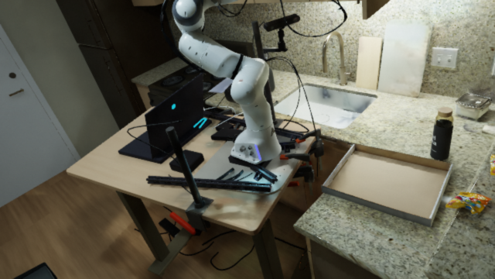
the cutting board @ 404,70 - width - 23 centimetres.
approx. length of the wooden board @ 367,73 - 31 centimetres.
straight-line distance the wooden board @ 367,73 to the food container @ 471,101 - 58 centimetres.
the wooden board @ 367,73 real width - 13 centimetres.
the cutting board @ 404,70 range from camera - 182 centimetres.
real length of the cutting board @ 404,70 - 41 centimetres.
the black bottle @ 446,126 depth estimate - 130 centimetres.
